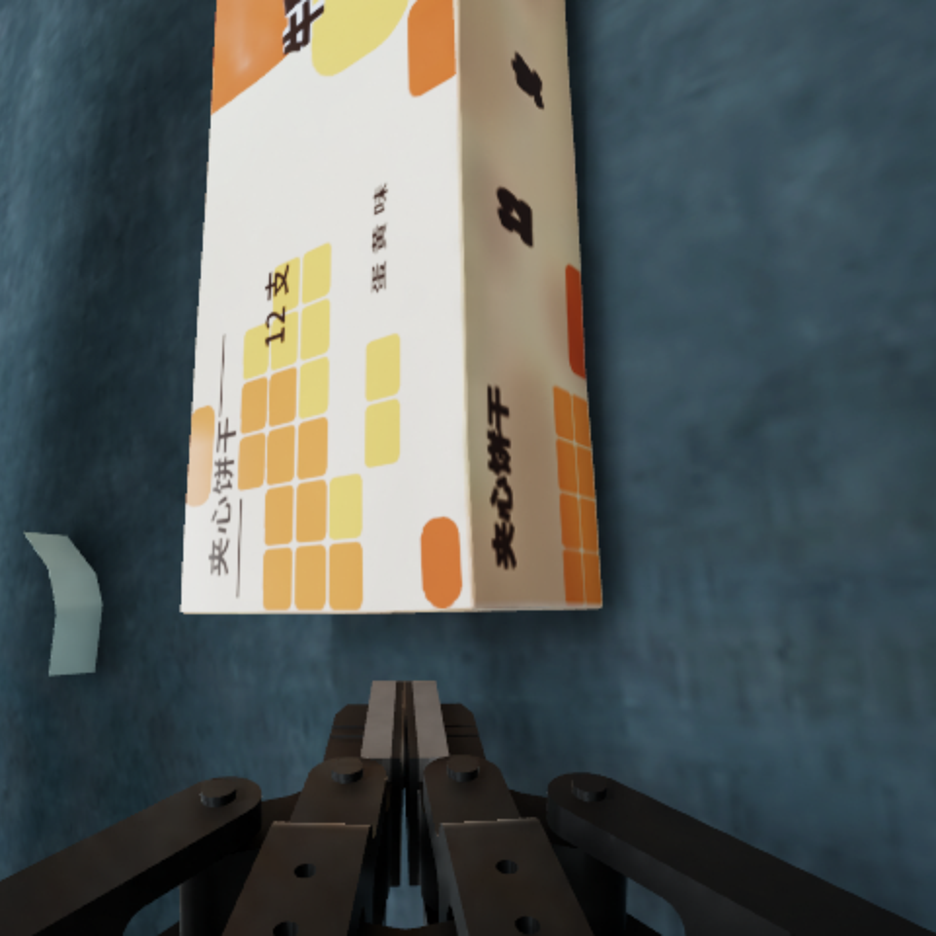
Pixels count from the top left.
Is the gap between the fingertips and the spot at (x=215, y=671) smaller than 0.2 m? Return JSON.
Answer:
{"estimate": true}
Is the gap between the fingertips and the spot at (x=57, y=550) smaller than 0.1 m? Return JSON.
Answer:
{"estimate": false}
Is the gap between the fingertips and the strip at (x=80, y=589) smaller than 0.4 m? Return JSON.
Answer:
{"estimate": true}
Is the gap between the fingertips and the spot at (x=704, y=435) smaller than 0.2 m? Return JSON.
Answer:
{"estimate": true}
